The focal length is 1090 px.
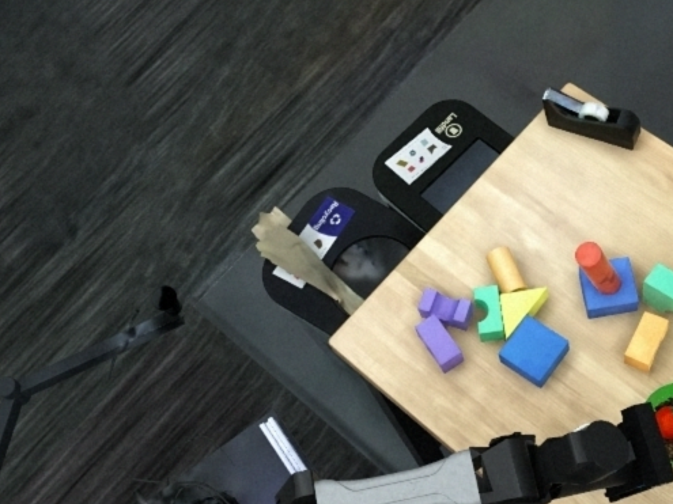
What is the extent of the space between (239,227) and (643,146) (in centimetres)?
145.8

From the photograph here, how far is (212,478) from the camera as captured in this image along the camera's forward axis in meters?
1.773

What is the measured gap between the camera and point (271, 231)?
7.678ft

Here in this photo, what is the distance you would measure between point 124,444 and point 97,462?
0.081m

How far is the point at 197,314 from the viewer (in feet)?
9.494

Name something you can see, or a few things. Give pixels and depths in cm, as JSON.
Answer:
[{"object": "red cylinder block", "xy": [596, 272], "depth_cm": 151.1}, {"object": "green arch block", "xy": [492, 300], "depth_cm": 163.9}, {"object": "tape dispenser", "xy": [560, 106], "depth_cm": 174.7}]

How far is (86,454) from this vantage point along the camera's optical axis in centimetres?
279.6

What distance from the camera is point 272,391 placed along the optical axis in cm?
275.8

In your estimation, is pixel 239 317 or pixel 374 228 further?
pixel 239 317

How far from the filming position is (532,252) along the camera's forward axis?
5.578 feet

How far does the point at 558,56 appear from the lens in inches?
117.77

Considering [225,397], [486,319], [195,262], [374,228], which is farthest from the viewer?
[195,262]

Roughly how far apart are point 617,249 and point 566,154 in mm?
188

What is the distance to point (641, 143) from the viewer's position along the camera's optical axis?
173.7cm

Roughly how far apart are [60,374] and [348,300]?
31.57 inches

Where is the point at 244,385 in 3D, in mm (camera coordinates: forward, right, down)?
(2782, -236, 340)

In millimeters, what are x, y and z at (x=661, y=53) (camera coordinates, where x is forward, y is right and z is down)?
(2927, 881, -539)
